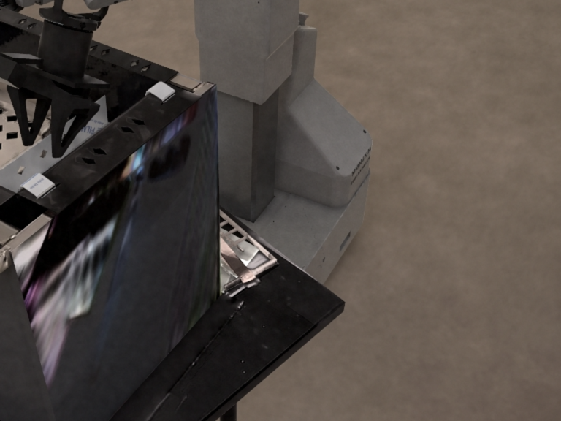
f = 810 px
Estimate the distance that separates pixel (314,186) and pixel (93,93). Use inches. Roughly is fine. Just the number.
43
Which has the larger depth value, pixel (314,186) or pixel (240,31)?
pixel (314,186)
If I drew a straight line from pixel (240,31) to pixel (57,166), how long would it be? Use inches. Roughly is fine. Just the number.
36
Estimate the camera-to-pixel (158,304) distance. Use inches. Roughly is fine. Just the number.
42
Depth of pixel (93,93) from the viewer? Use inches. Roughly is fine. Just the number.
42
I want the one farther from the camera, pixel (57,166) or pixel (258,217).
pixel (258,217)
